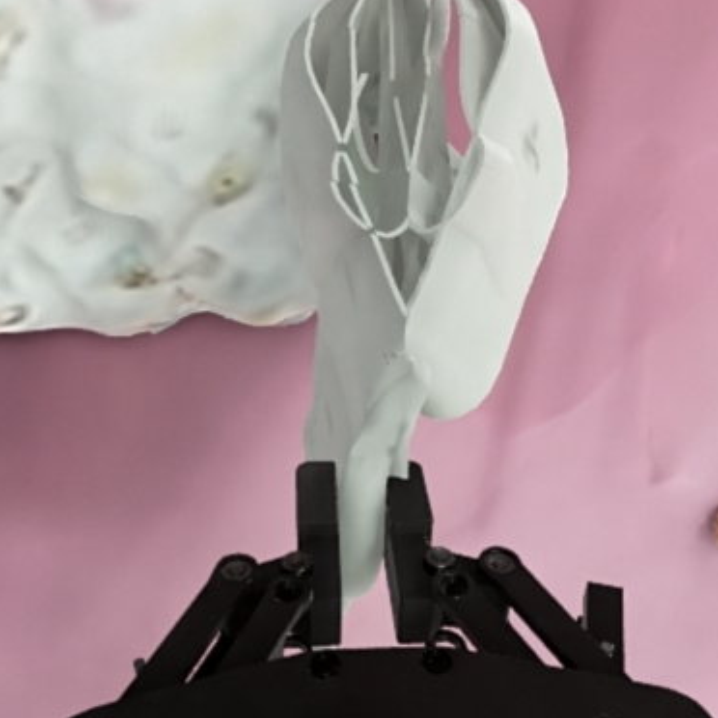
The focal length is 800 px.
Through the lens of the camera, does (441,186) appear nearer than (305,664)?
No

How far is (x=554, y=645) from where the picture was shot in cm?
11.9

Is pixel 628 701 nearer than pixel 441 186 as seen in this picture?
Yes

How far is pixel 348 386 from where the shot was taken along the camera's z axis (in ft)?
0.628

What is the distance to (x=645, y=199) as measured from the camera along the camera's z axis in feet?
1.420

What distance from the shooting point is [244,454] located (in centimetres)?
42.5

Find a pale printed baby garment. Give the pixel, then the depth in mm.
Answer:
(371, 55), 275 mm

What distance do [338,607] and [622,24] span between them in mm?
339

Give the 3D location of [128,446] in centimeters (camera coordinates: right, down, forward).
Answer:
(-11.6, 4.5, 39.8)

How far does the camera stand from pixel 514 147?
7.30 inches

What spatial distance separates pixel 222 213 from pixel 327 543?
0.678 feet

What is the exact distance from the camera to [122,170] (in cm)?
29.7

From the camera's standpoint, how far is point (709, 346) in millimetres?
505

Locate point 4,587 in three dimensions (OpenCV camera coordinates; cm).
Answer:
(-18.8, 12.2, 41.3)

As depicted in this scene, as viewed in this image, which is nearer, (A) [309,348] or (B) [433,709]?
(B) [433,709]

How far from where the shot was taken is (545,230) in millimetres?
197

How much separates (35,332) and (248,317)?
0.094 m

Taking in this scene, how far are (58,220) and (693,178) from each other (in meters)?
0.321
